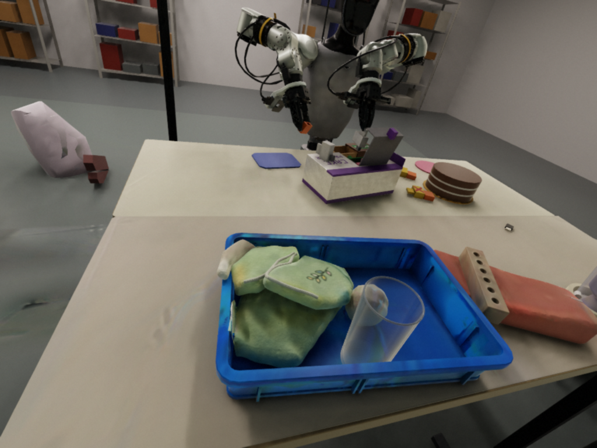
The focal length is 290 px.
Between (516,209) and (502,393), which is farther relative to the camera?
(516,209)

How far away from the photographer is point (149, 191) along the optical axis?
64.1cm

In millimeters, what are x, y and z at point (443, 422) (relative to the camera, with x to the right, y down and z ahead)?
(545, 741, 1093)

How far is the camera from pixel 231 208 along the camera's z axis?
25.19 inches

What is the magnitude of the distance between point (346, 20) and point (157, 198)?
2.451ft

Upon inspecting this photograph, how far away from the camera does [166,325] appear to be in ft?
1.272

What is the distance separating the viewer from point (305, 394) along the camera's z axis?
0.346 meters

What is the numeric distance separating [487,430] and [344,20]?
59.58 inches

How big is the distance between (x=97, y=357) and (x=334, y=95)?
942 mm

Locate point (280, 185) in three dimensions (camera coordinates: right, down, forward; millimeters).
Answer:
(-48, -102, 766)

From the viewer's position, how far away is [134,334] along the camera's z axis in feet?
1.217

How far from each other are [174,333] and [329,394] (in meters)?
0.210

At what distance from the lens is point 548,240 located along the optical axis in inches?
29.96

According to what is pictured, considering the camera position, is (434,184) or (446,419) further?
(446,419)

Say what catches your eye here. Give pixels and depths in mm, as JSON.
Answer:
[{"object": "cake", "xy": [456, 191], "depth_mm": 835}, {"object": "light green cloth", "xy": [284, 281], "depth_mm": 366}, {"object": "blue sheet", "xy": [285, 162], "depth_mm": 882}, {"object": "block", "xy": [487, 296], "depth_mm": 440}, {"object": "clear cylinder", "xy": [400, 306], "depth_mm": 355}, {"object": "printer", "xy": [375, 170], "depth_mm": 744}]

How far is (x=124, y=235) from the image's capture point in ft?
1.689

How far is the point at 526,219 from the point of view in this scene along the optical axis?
0.844 m

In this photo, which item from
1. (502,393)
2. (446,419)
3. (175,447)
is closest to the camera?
(175,447)
